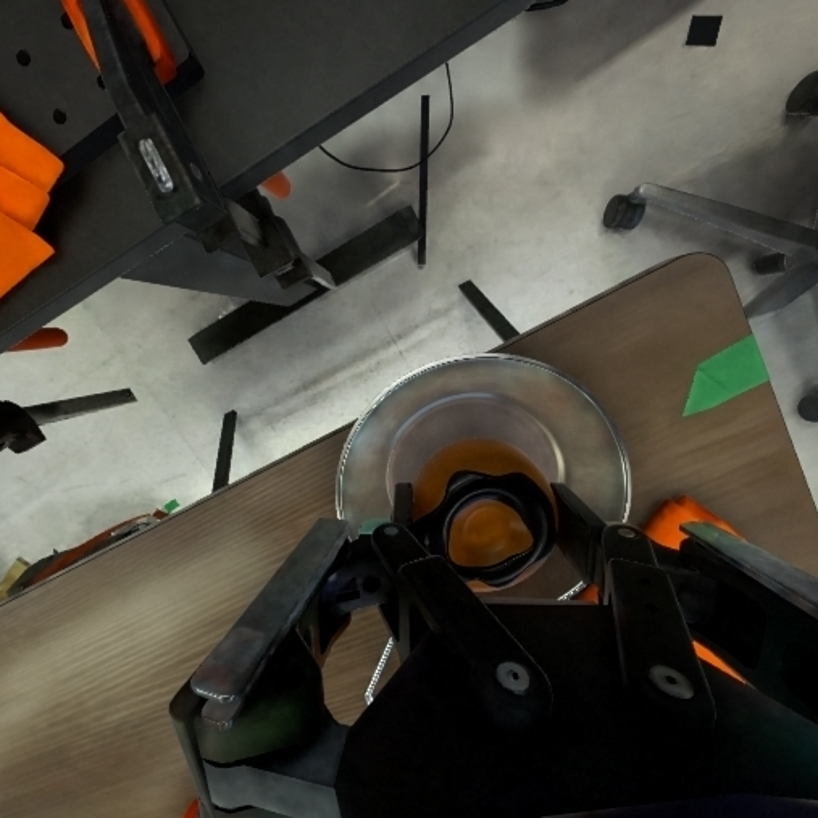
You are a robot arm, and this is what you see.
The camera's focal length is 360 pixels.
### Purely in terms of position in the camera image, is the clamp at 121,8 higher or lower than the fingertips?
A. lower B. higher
B.

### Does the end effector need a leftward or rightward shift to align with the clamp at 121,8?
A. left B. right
A.

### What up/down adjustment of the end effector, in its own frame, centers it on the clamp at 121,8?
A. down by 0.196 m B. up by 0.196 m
B.

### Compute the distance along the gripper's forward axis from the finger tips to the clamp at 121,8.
0.005 m

